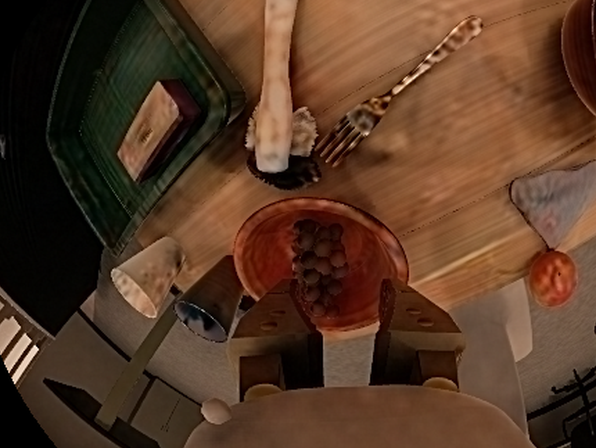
[INFO] the grey blue cloth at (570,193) from gripper fingertips: 27.4cm.
[INFO] the spot at (300,243) from gripper fingertips: 6.3cm.
[INFO] the dark cup located at (204,298) from gripper fingertips: 16.0cm.
[INFO] the white handled brush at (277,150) from gripper fingertips: 12.2cm.
[INFO] the dark grapes from gripper fingertips: 5.1cm.
